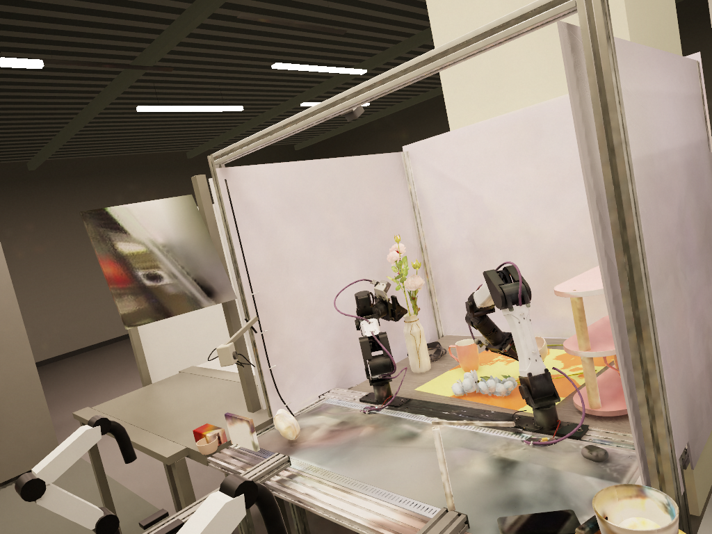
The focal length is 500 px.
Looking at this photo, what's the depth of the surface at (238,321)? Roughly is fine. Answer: approximately 2.0 m
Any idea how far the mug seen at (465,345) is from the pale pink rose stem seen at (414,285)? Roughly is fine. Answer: approximately 0.3 m
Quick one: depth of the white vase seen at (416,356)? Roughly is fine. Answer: approximately 2.0 m
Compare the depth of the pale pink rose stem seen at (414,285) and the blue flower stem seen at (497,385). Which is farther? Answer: the pale pink rose stem
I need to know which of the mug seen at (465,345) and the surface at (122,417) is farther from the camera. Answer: the surface at (122,417)
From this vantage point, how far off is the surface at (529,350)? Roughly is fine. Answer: approximately 1.4 m
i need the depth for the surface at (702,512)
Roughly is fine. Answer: approximately 2.0 m
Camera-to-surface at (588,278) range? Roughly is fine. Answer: approximately 1.5 m
